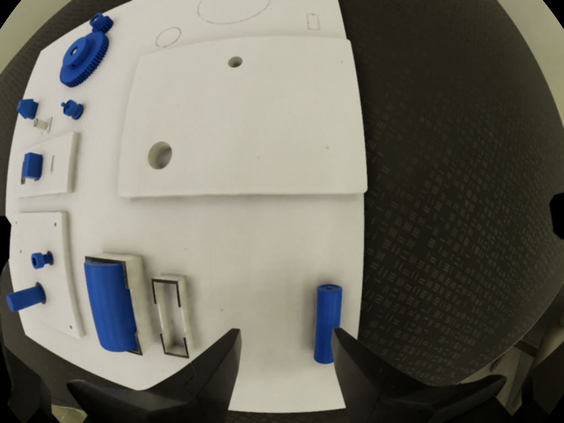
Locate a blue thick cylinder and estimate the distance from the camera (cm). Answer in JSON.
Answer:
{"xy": [107, 297], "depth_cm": 10.2}

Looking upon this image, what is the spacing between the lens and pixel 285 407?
13.2 cm

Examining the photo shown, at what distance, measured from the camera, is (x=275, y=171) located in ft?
0.393

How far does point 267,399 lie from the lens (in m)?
0.132

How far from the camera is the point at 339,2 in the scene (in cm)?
14.1

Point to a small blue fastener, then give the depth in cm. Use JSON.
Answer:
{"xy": [41, 259], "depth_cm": 11.0}

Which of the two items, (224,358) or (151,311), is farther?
(151,311)

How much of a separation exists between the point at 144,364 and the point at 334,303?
0.156 meters

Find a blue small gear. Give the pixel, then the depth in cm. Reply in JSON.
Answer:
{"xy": [103, 22], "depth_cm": 12.2}

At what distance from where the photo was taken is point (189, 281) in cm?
13.3

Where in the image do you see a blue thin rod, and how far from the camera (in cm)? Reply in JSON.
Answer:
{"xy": [324, 296], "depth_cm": 11.9}

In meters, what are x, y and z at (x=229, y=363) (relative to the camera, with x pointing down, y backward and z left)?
(0.061, -0.077, 0.021)

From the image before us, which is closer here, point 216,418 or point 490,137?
point 216,418

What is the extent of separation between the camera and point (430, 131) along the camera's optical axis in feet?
0.459

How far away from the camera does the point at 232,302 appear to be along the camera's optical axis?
133mm

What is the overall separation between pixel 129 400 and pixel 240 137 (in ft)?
0.400

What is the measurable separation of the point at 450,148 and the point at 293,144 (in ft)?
0.411

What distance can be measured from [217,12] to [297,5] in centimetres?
6.5

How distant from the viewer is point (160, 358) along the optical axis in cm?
13.2

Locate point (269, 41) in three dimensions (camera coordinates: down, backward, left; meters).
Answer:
(-0.109, -0.121, 0.008)

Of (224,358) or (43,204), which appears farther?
(43,204)

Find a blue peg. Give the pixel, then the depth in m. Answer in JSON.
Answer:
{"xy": [36, 294], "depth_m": 0.113}

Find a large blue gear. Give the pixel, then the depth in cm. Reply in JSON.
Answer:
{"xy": [89, 59], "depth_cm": 12.4}
